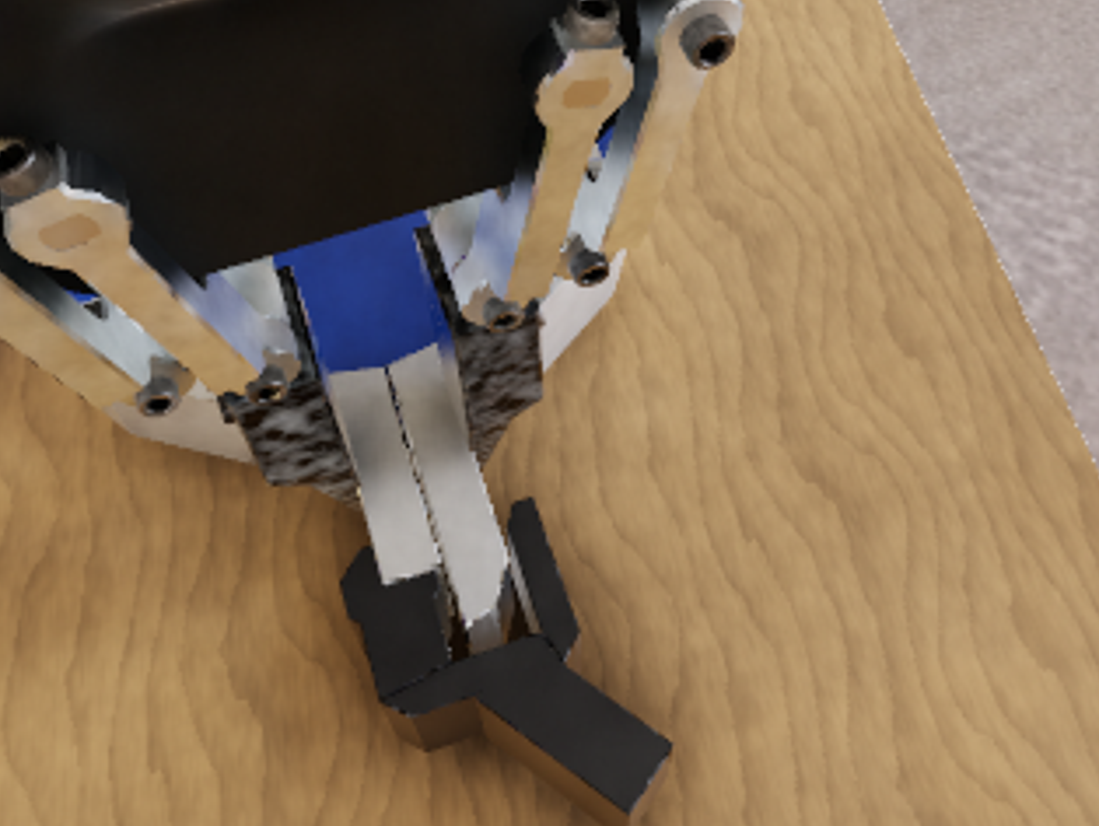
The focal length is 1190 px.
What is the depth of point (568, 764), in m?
0.17
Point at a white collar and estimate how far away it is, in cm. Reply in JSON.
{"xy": [477, 694], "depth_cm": 17.9}
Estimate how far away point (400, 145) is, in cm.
12.9
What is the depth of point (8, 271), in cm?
11.6
